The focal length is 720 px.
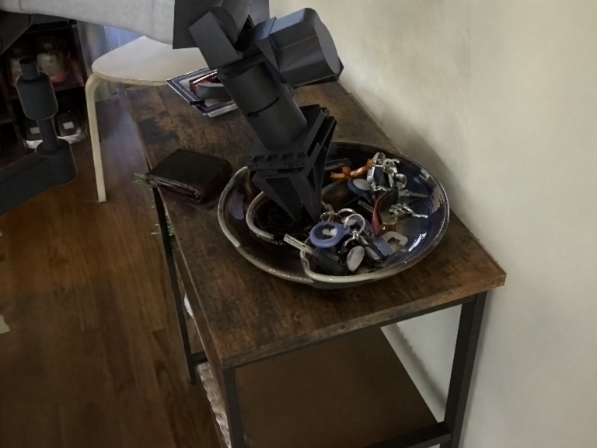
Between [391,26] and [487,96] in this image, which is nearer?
[487,96]

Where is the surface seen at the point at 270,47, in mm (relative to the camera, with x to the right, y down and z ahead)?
(-27, -176, 716)

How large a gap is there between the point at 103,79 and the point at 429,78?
129.1 centimetres

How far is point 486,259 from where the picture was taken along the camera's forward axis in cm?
87.0

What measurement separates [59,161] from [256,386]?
699 mm

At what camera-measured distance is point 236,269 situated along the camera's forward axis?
2.854ft

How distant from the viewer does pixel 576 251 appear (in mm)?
712

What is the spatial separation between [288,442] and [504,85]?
1.991 feet

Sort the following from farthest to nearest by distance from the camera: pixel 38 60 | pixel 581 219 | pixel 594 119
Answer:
pixel 38 60
pixel 581 219
pixel 594 119

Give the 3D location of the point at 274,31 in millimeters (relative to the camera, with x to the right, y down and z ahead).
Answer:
(-24, -192, 718)

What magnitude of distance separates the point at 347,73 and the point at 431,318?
42.6cm

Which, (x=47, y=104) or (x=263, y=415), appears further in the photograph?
(x=263, y=415)

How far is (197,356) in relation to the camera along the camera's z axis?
1636 millimetres

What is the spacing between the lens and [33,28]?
2160 mm

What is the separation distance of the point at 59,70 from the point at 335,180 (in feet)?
5.55

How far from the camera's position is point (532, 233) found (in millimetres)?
780

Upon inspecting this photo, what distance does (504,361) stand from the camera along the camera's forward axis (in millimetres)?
905

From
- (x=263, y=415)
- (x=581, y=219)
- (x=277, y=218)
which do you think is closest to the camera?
(x=581, y=219)

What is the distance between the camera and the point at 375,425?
1.08m

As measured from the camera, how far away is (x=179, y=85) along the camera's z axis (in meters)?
1.19

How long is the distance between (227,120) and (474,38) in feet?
1.51

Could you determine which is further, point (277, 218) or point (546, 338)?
point (277, 218)

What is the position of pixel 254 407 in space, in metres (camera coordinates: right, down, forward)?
(-0.068, 0.286, 1.120)
